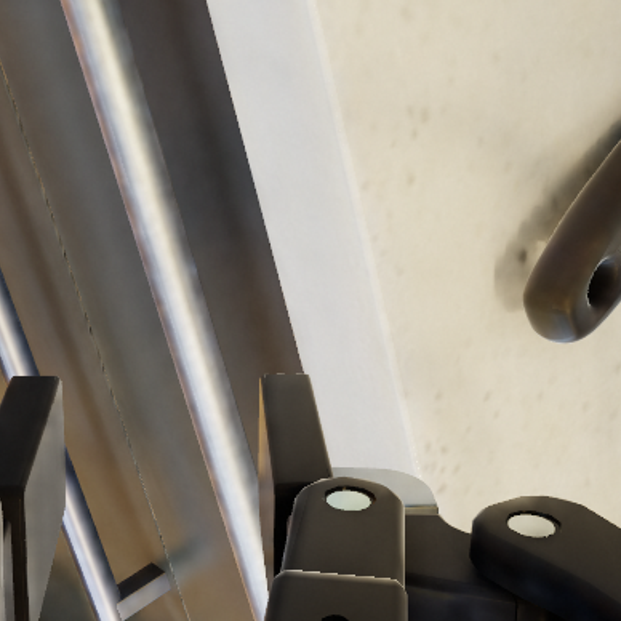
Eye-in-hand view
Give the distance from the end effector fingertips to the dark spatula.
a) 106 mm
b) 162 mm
b

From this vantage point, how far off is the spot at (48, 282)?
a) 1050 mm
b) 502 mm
b

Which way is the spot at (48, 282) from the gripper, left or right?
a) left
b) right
a

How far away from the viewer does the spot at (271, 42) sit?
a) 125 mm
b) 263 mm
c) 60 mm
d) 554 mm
b

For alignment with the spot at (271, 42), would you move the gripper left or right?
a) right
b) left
a

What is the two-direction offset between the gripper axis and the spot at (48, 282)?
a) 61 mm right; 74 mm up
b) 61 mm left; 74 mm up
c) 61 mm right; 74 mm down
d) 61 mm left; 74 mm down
d

